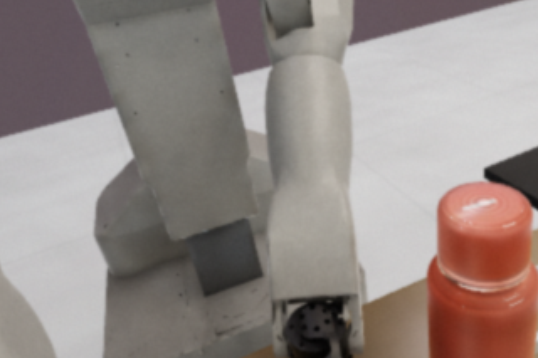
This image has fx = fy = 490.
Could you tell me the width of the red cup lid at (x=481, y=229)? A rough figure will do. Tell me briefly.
Somewhere near 6 cm.
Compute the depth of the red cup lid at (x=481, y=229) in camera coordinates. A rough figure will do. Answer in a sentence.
I'd estimate 30 cm.
